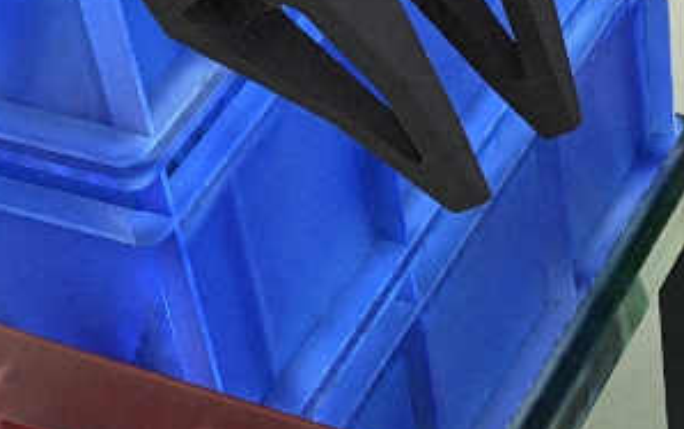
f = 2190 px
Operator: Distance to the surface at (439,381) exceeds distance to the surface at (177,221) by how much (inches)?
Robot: 11.0 inches
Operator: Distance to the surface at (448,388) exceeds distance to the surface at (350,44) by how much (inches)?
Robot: 24.0 inches
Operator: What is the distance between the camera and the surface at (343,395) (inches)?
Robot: 36.3 inches
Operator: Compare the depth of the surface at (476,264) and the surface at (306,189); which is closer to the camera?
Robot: the surface at (306,189)
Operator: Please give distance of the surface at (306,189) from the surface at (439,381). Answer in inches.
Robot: 7.8 inches
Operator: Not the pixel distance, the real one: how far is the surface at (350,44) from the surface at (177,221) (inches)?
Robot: 12.8 inches
